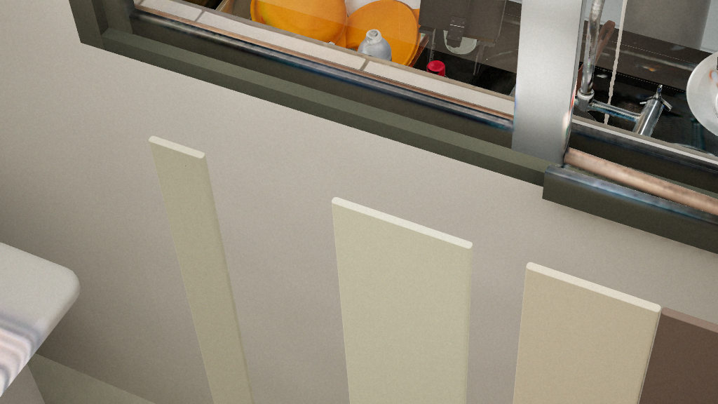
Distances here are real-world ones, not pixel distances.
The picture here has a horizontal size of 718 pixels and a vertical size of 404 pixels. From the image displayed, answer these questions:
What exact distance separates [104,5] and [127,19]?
0.04m

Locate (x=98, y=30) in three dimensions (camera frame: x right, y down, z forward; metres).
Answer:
(-0.414, -0.273, 1.901)

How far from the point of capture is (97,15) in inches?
74.05

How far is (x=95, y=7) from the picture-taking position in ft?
6.13

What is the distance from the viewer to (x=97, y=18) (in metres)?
1.89

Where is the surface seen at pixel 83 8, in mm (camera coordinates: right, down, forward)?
(-432, -303, 1878)

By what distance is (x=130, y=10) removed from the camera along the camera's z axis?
1.88 meters

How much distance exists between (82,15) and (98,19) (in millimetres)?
27

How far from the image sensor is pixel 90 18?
1.89 meters

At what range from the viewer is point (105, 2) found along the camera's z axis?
6.170ft

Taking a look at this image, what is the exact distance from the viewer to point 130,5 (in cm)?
187.6

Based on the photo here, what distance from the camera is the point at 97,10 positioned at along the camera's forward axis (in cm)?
187.7

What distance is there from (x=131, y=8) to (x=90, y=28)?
8.0 centimetres

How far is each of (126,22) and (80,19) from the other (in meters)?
0.08

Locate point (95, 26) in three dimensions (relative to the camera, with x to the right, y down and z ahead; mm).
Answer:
(-419, -279, 1897)

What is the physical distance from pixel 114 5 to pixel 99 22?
0.128ft

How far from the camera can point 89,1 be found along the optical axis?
1858 mm
